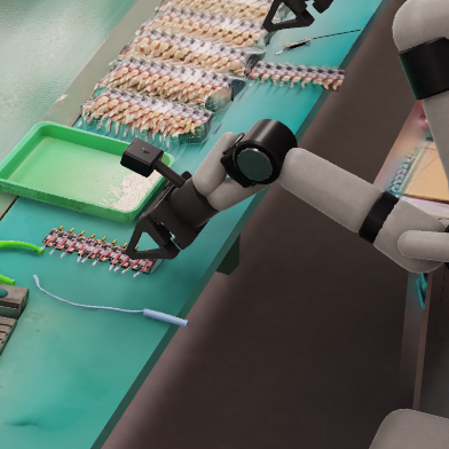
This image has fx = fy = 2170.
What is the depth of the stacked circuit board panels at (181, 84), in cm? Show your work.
True size ≈ 16.3 cm
Edge pixels: (114, 70), (223, 94)
Apparent size = √((223 − 114)² + (94 − 70)²) = 112 px
Distance from the camera = focal length × true size / apparent size = 2170 × 16.3 / 112 = 315.8 cm
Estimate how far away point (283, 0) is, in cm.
306.5
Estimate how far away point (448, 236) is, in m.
2.563
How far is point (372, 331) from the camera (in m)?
3.906
